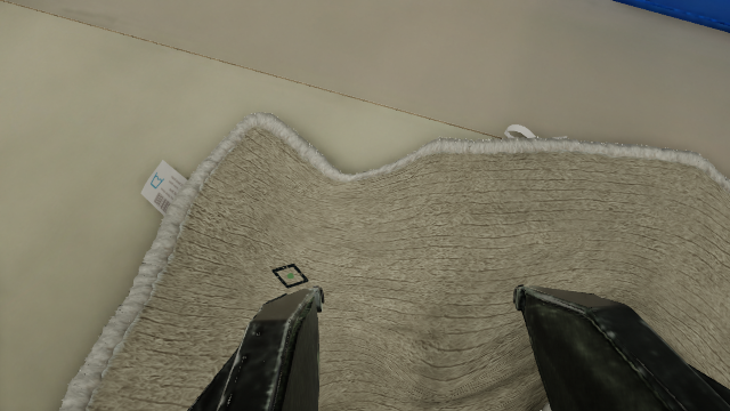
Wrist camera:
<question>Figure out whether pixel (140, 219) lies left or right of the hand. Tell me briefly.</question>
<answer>To grasp pixel (140, 219), the jaws have to slide left.</answer>
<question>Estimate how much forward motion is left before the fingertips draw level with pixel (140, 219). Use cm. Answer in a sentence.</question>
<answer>Looking down the gripper's axis, the fingertips are behind pixel (140, 219) by 14.3cm.</answer>
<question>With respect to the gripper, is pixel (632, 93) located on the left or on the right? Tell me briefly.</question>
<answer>Pixel (632, 93) lies to the gripper's right.</answer>
